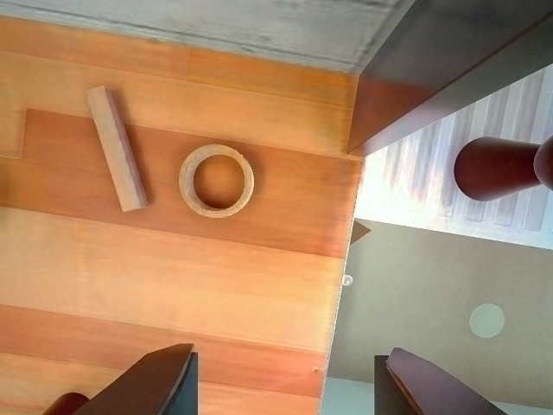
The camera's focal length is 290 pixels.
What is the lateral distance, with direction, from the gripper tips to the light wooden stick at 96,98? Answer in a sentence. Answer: The lateral offset of the light wooden stick from the gripper fingertips is 0.100 meters left.
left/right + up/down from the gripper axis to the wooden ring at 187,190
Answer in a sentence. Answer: Aligning the claw with the wooden ring at 187,190 in the gripper's frame takes 0.050 meters left and 0.043 meters up.
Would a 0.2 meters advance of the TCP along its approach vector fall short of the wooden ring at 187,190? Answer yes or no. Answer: No
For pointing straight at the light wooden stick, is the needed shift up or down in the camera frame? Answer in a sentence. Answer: To point right at the light wooden stick, the image-frame shift for the gripper is up.
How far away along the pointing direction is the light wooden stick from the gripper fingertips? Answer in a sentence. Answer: Projected onto the approach axis, the distance from the fingertips to the light wooden stick comes to 0.096 meters.
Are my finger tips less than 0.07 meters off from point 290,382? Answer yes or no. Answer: No
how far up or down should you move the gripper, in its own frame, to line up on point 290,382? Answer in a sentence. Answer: The up/down offset of point 290,382 from the tool axis, in the gripper's own frame, is 0.077 meters down.
